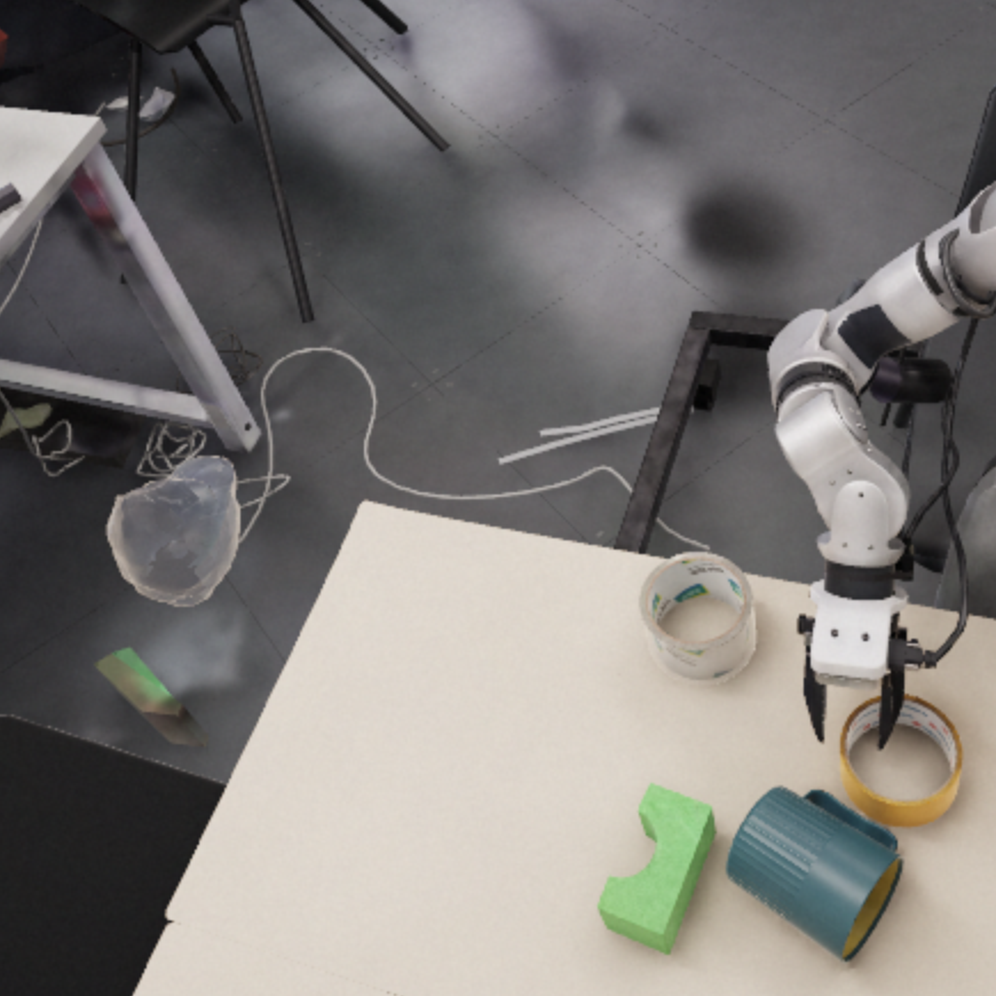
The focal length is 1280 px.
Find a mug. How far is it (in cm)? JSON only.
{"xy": [857, 866], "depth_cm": 85.4}
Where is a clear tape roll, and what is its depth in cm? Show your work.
Position in the image: (701, 575)
Edge pixels: (697, 552), (697, 684)
Size in pixels = 684 - 552 = 132 px
True size ≈ 10.6 cm
Distance from the camera = focal length * true size / size in pixels = 1280 * 10.6 / 132 = 102.8 cm
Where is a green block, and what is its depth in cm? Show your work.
Position in the image: (653, 914)
Edge pixels: (630, 938), (684, 796)
Size in pixels = sqrt((684 - 630)^2 + (938 - 796)^2) = 152 px
True size ≈ 10.6 cm
Distance from the camera = focal length * true size / size in pixels = 1280 * 10.6 / 152 = 89.3 cm
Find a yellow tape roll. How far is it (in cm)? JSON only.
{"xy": [880, 807], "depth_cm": 92.7}
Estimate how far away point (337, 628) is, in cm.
114.4
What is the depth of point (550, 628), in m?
1.104
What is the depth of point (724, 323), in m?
2.175
